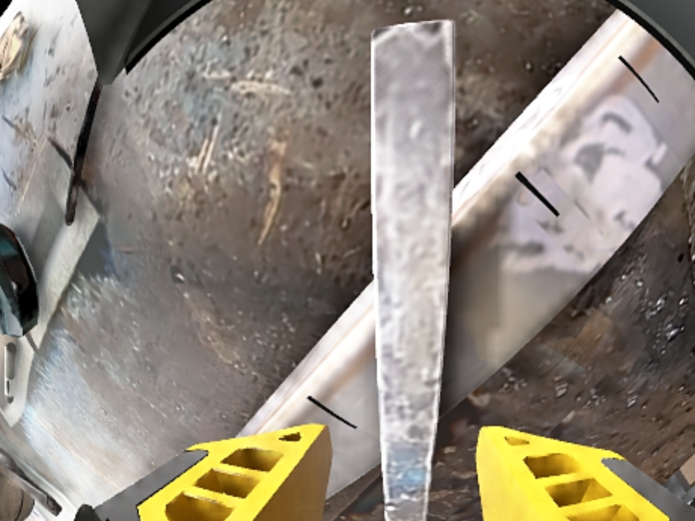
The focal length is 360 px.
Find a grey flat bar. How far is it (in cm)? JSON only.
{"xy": [416, 193], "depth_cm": 9.1}
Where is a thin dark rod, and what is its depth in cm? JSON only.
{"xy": [82, 139], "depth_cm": 13.1}
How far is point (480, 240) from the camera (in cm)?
10.3
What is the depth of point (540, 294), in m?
0.108
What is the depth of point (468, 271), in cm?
10.6
